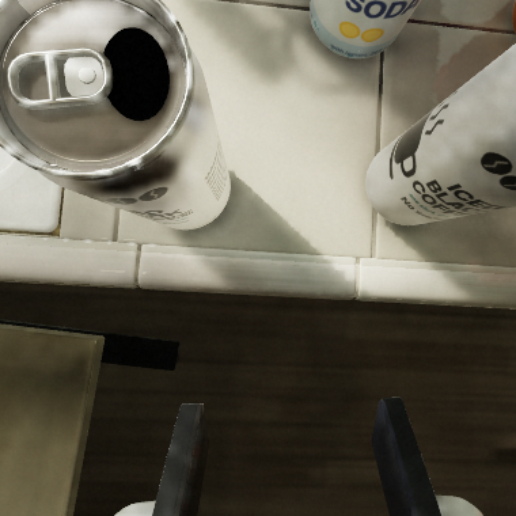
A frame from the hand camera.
| sideways offset of point (357, 265) from fingertips | Right 5 centimetres. |
| TCP correction for point (340, 86) | Right 4 centimetres, up 8 centimetres. |
| forward fingertip travel left to point (340, 86) | 20 centimetres. |
